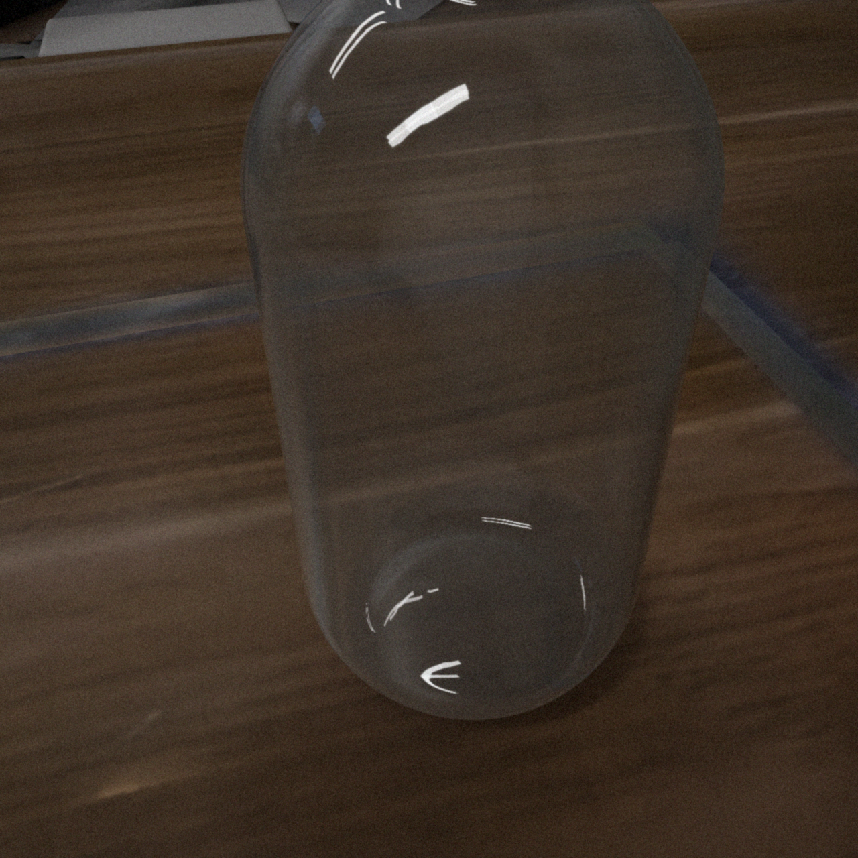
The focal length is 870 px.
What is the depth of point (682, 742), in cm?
15.3
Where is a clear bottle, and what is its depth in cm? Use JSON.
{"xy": [534, 177], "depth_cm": 8.6}
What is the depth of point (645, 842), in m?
0.14
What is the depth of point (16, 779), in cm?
14.9
